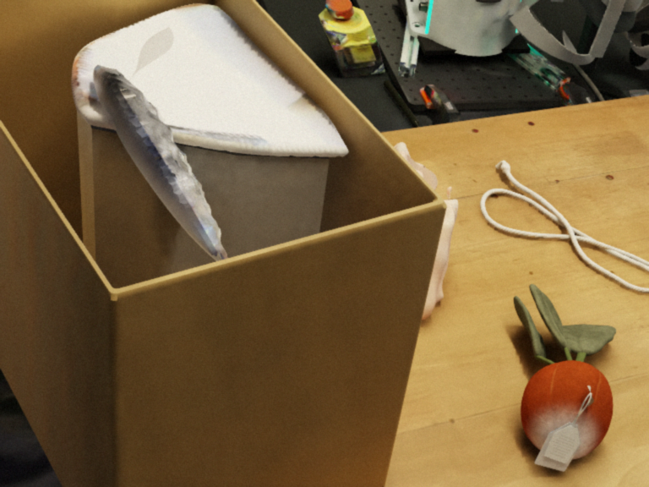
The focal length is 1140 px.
Question: What's the camera's distance to the plush radish toy at (582, 402)?
Answer: 1.00 m.

Question: I'm wondering how far the headset at (599, 12) is from the plush radish toy at (582, 402).
Answer: roughly 0.89 m

Question: what depth is the thin white rope at (582, 238) at
Answer: Close to 1.27 m.

